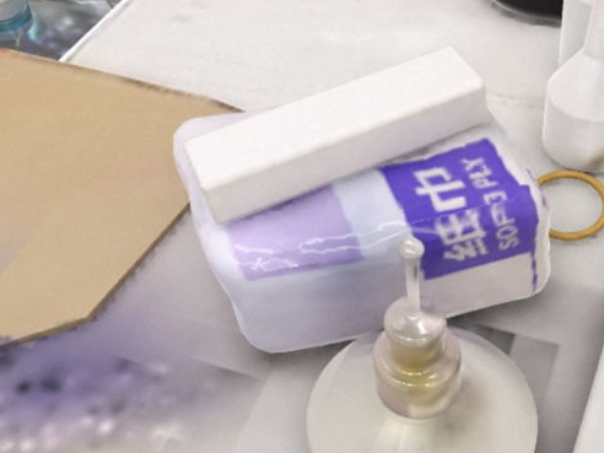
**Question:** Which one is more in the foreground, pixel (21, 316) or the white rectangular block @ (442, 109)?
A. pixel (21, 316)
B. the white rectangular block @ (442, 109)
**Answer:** B

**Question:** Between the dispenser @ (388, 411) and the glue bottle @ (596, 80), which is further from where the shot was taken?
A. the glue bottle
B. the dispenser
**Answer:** A

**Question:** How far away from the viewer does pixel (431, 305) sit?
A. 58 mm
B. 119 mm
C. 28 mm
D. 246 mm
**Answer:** D

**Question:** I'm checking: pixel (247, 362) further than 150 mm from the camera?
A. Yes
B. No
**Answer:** A

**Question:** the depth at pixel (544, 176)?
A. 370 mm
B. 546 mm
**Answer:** A

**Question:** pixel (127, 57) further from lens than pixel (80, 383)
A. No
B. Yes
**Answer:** B

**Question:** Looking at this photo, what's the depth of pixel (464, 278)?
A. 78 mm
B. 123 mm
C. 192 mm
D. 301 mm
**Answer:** D

